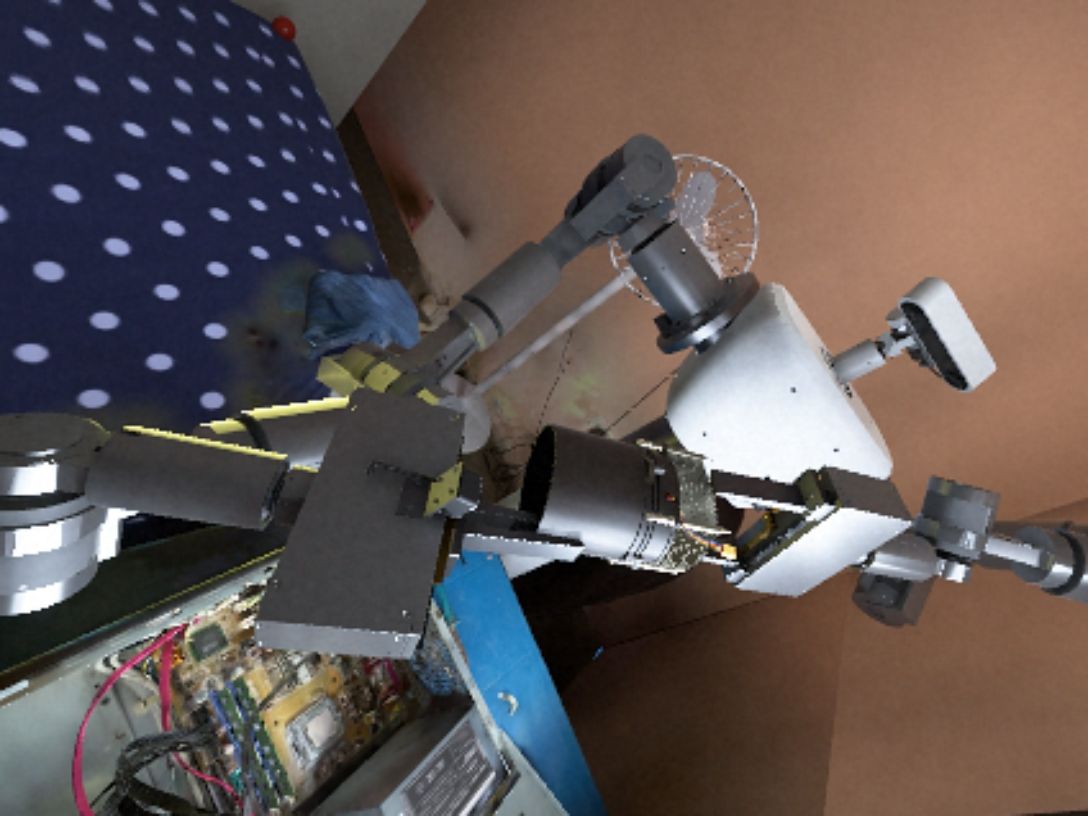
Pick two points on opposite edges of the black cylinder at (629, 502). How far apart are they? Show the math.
True size ≈ 17.1 cm
Opposite edges: (523, 484), (717, 517)
Size in pixels = √((717 − 523)² + (517 − 484)²) = 197 px
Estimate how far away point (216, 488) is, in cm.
28.5
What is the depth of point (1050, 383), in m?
1.260
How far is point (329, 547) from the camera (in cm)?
28.6
